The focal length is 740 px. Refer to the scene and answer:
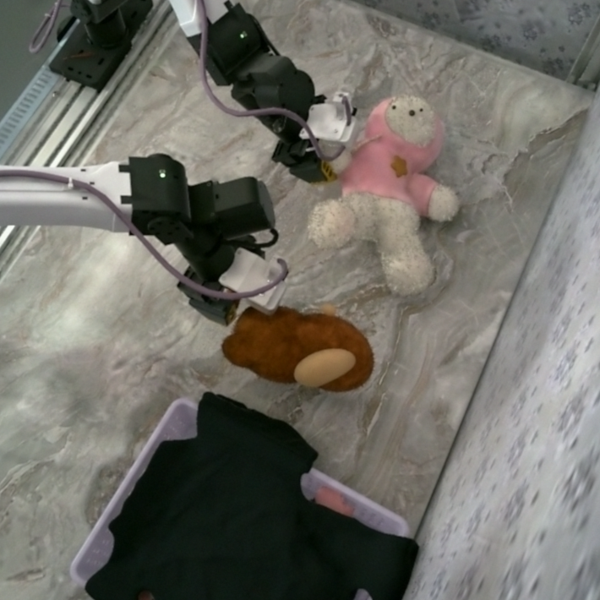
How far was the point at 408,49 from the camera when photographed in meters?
1.27

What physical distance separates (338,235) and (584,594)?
69.9 cm

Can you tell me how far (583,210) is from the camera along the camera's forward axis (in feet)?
2.65

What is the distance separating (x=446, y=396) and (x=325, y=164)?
1.229 feet

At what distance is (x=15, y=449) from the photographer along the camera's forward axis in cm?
102.6

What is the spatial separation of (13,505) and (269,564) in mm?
373

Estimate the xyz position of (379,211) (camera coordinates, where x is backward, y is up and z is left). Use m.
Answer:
(-1.064, 0.127, -0.114)

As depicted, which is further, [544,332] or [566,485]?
[544,332]

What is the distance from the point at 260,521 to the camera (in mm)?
900

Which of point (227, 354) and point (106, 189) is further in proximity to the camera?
point (227, 354)

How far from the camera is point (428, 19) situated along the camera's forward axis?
1342 millimetres

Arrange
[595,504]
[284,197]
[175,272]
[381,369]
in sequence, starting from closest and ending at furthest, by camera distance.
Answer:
[595,504]
[175,272]
[381,369]
[284,197]

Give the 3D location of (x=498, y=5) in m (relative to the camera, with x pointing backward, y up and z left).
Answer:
(-1.243, 0.495, -0.333)

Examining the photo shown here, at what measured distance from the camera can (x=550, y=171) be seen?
46.61 inches

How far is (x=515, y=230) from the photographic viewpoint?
1146 mm

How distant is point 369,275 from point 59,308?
46.7cm

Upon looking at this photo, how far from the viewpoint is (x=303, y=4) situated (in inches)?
51.67

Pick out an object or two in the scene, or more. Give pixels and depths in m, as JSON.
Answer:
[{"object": "orange brown plush toy", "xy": [314, 343], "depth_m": 0.913}]
